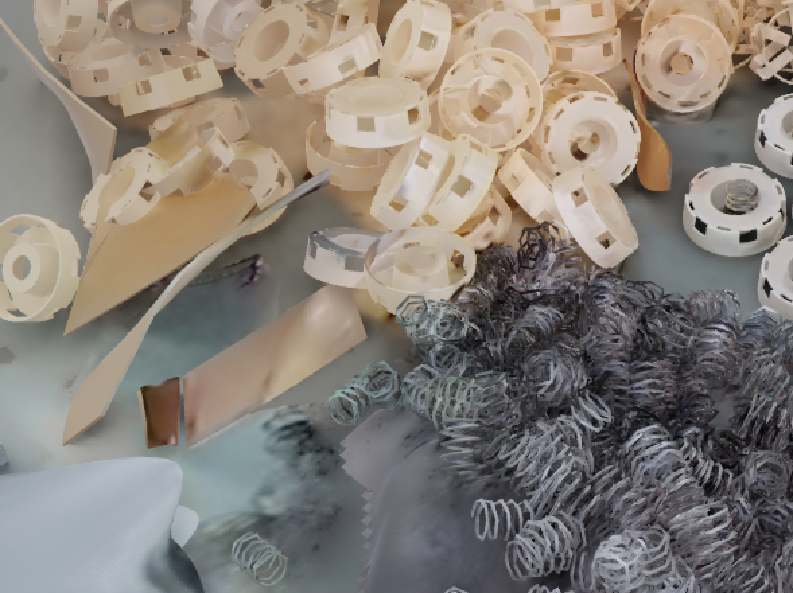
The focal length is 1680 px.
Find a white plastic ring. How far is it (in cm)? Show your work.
Pixel: (707, 196)
Edges: (683, 209), (785, 209)
Apparent size = 785 - 683 = 102 px
Real size: about 6.9 cm
Distance = focal length * real size / apparent size = 1680 * 6.9 / 102 = 113.6 cm
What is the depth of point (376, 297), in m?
0.992
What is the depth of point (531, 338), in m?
0.984
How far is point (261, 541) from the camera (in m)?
0.907
